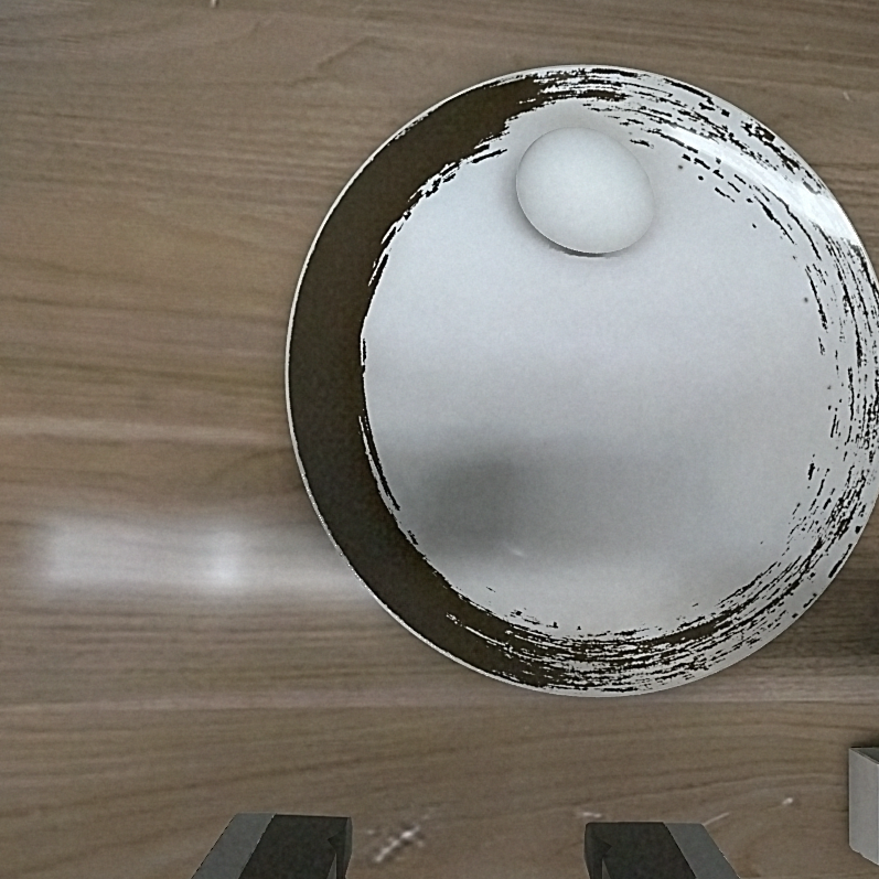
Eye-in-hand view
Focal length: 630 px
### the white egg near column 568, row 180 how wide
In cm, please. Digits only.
5.6

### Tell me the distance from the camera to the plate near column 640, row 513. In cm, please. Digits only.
27.4

